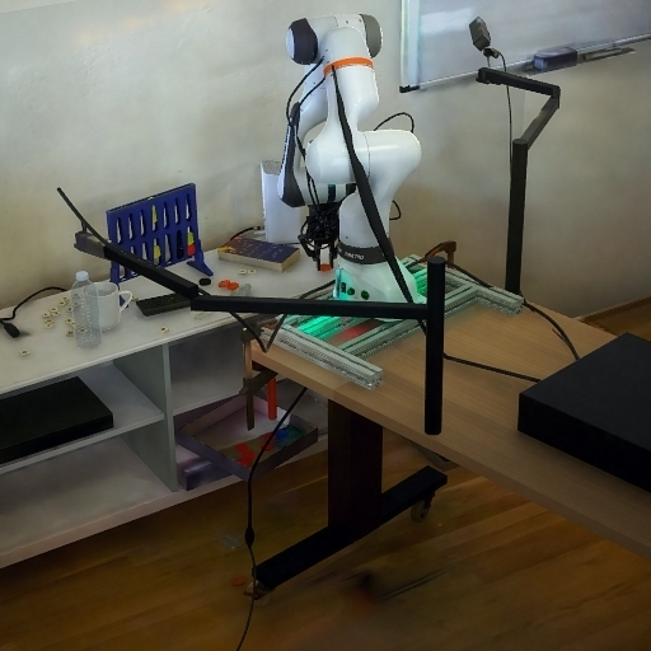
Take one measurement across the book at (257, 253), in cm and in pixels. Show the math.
Actual size ≈ 20.6 cm
Endpoints: (220, 246), (294, 261)
Apparent size = √((294 - 220)² + (261 - 246)²) = 76 px
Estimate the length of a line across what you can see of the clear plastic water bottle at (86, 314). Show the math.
Actual size ≈ 6.2 cm
Endpoints: (72, 316), (99, 313)
Apparent size = √((99 - 72)² + (316 - 313)²) = 27 px
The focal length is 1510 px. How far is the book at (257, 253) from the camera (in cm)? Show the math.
Distance from the camera = focal length · actual size / apparent size = 1510 · 20.6 / 76 = 409.3 cm
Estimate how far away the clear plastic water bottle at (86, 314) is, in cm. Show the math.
Distance from the camera = focal length · actual size / apparent size = 1510 · 6.2 / 27 = 346.7 cm
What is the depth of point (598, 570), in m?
3.791
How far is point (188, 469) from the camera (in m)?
3.856
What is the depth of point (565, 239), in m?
4.767
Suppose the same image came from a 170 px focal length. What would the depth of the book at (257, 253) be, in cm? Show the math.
Distance from the camera = focal length · actual size / apparent size = 170 · 20.6 / 76 = 46.1 cm
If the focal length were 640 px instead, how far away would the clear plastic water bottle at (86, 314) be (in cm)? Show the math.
Distance from the camera = focal length · actual size / apparent size = 640 · 6.2 / 27 = 147.0 cm
